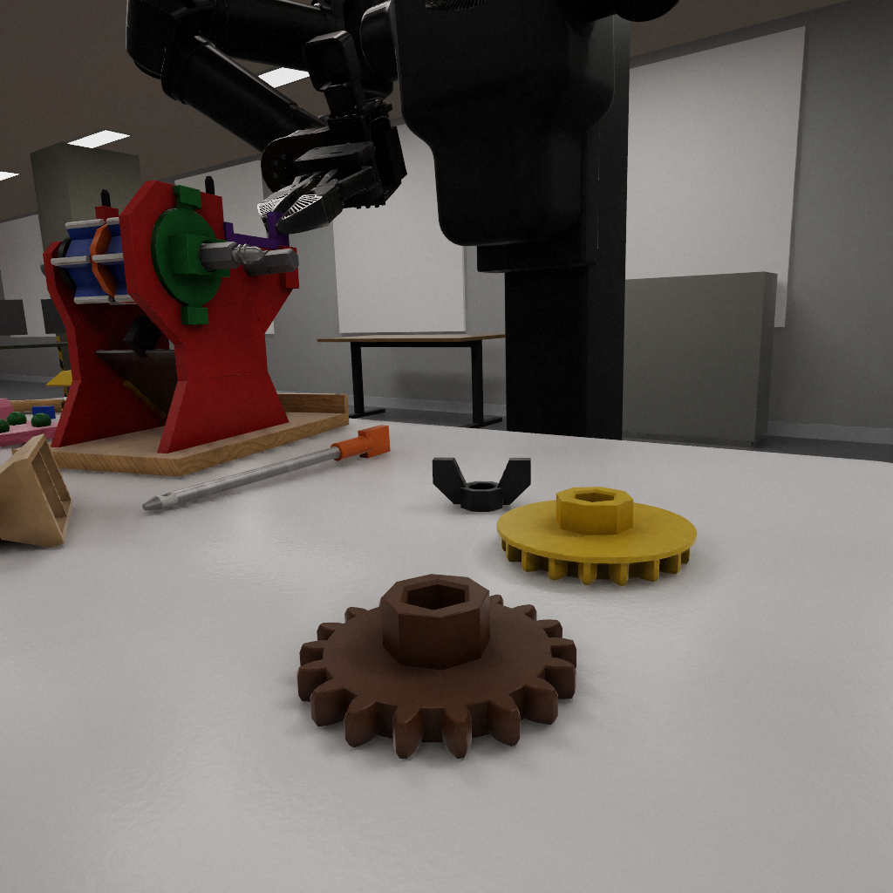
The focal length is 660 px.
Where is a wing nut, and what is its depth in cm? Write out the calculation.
Pixel: (514, 473)
Edges: (434, 484), (530, 484)
Apparent size = 530 − 434 = 96 px
Physical size ≈ 5.5 cm
Depth = focal length × physical size / apparent size = 660 × 5.5 / 96 = 37.8 cm
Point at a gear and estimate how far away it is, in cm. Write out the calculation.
Pixel: (434, 644)
Edges: (299, 666), (576, 666)
Apparent size = 576 − 299 = 277 px
Physical size ≈ 7.8 cm
Depth = focal length × physical size / apparent size = 660 × 7.8 / 277 = 18.6 cm
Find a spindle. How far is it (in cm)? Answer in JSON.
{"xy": [377, 443], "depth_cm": 53.5}
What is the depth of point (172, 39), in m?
0.753
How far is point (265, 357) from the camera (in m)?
0.604
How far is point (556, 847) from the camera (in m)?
0.133
